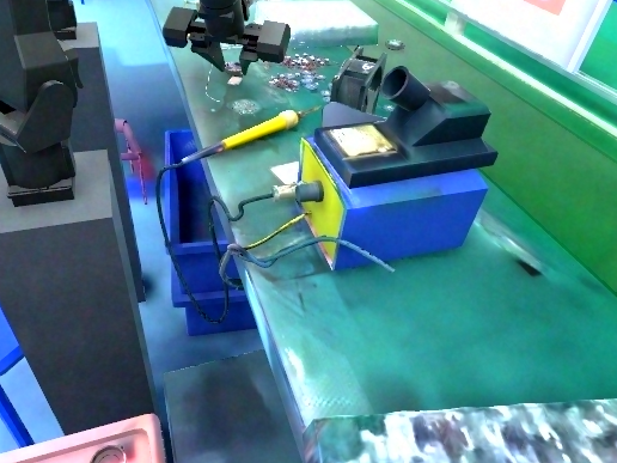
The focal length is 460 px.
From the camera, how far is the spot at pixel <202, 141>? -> Roughly 62.5 cm.
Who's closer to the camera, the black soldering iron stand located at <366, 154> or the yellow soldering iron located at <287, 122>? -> The black soldering iron stand.
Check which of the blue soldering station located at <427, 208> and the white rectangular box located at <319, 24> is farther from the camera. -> The white rectangular box.
